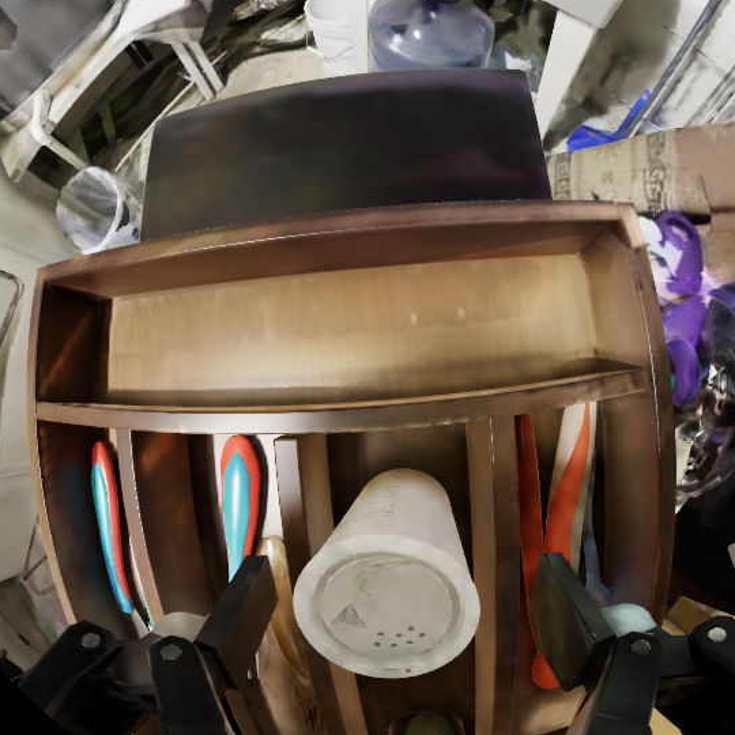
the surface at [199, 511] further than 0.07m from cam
yes
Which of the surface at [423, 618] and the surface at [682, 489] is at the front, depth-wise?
The surface at [423, 618] is nearer.
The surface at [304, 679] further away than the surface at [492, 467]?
yes
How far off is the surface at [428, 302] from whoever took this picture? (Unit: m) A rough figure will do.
Maybe 0.16m.
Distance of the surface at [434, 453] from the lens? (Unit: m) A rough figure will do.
Looks like 0.16m.
